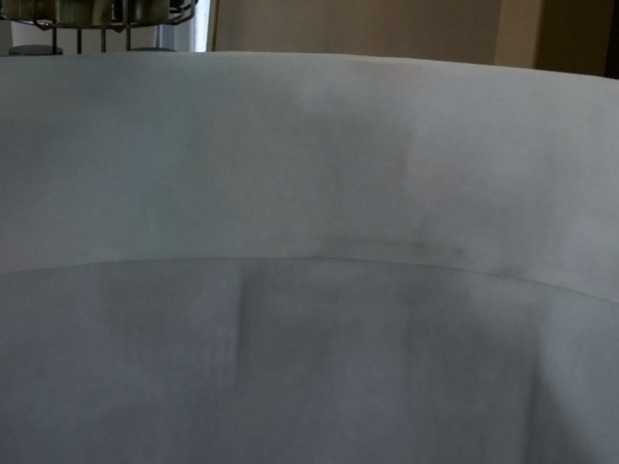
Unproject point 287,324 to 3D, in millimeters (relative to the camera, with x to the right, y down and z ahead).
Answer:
(-4, 18, 371)

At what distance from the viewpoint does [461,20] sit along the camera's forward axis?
59.9 cm

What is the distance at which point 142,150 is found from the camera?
36.7cm

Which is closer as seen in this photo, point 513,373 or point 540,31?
point 513,373

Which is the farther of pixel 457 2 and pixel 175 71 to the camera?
pixel 457 2

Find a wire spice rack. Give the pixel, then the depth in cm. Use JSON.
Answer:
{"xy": [195, 0], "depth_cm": 152.1}

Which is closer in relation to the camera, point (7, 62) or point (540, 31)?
point (7, 62)

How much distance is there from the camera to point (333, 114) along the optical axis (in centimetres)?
37.5

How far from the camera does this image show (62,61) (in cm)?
36.3

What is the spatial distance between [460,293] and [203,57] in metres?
0.069

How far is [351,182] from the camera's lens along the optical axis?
0.376 metres

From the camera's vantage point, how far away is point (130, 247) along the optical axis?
1.199ft

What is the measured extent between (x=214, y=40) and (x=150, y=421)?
100.9 cm

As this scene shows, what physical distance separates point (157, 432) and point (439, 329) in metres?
0.059

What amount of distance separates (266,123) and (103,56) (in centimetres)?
3.5

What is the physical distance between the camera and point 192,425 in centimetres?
37.1

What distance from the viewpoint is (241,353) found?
372 millimetres

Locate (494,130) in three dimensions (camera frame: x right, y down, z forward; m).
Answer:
(0.036, -0.020, 0.370)
